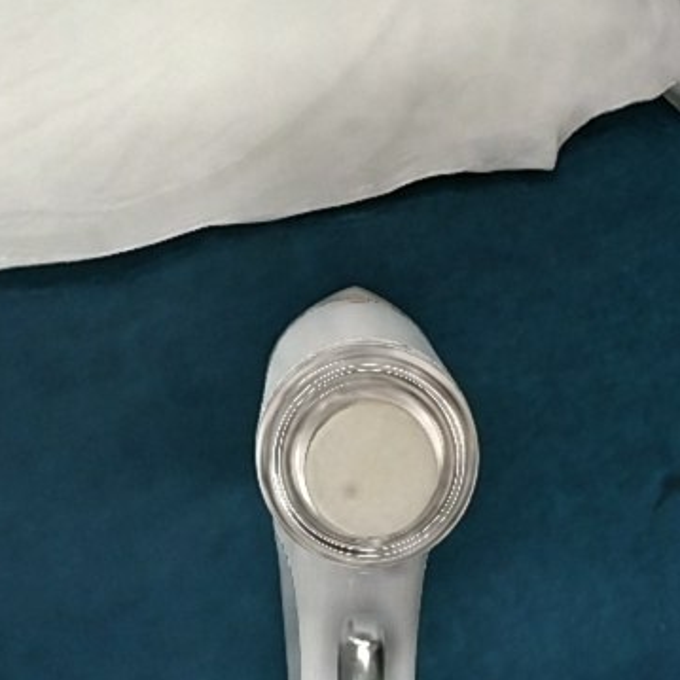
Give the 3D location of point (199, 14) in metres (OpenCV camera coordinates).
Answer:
(-0.058, -0.135, 0.205)

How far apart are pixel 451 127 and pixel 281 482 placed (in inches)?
6.01

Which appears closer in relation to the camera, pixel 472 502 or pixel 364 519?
pixel 364 519

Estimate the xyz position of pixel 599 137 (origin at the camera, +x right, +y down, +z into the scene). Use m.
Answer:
(0.114, -0.089, 0.220)

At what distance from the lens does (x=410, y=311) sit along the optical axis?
225 mm

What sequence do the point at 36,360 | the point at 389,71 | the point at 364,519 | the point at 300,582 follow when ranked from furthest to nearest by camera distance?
the point at 36,360 → the point at 389,71 → the point at 300,582 → the point at 364,519

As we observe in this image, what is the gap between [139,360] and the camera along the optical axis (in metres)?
0.23

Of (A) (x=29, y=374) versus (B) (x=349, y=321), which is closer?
(B) (x=349, y=321)

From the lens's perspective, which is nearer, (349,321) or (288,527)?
(288,527)

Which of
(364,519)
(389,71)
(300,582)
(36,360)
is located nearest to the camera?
(364,519)

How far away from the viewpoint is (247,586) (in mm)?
235

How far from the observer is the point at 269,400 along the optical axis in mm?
134

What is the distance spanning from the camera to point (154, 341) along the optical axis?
8.86 inches

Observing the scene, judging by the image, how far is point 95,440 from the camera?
8.99 inches

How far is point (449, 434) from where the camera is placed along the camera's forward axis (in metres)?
0.13

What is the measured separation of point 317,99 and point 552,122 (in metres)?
0.10

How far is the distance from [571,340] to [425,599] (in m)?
0.13

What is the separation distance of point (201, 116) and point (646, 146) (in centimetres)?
19.2

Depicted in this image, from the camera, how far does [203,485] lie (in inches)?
9.08

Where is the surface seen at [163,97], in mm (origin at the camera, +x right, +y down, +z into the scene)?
(-72, -99, 206)

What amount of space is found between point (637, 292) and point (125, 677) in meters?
0.27

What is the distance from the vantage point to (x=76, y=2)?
0.20m

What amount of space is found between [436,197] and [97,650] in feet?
0.79
